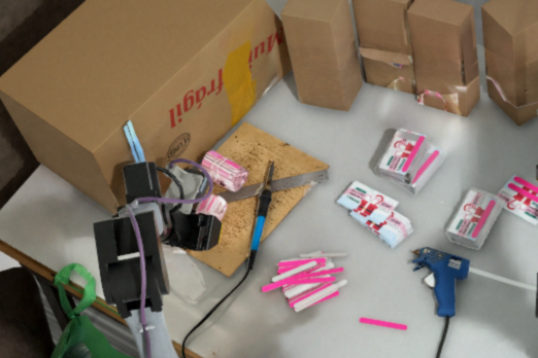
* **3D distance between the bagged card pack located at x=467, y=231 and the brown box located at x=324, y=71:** 0.4 m
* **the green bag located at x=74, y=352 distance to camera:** 3.1 m
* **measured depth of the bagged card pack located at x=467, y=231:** 2.8 m
